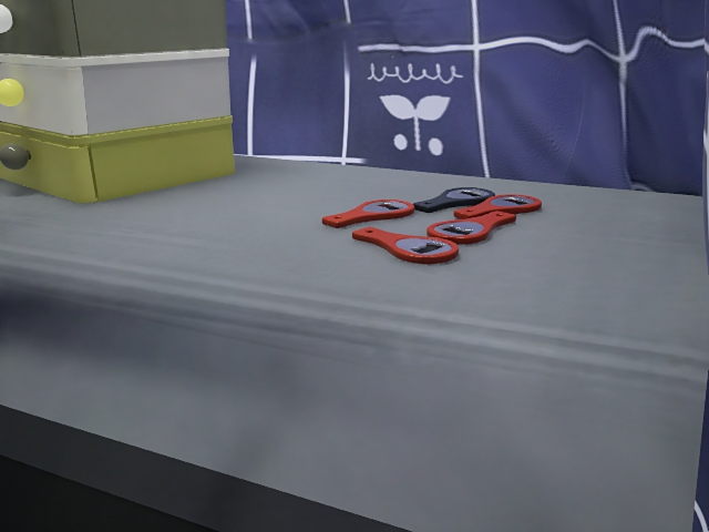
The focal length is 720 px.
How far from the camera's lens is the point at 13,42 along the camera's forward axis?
0.721 m

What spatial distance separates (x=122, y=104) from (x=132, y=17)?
0.084m

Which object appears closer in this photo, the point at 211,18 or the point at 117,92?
the point at 117,92

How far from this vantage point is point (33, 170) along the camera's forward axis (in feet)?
2.495

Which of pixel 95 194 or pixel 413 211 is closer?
pixel 413 211

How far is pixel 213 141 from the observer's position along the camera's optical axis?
806mm

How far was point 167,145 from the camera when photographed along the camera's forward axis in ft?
2.508

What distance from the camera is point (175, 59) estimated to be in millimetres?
746

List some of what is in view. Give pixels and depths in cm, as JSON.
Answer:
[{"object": "black bottle opener", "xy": [458, 195], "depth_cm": 70.3}, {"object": "red bottle opener", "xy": [449, 252], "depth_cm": 53.5}]

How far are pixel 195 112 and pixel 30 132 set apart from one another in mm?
168

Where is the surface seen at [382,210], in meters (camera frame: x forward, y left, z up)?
(0.655, -0.026, 0.051)

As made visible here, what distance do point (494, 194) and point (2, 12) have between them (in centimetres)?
50.6

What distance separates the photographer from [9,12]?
0.705 metres

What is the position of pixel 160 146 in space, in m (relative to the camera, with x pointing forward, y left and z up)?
(0.758, 0.204, 0.125)

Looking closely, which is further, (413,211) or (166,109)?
(166,109)

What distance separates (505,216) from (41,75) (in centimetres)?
46.3

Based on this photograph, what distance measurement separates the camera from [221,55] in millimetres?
786

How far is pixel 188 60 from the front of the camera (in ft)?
2.493
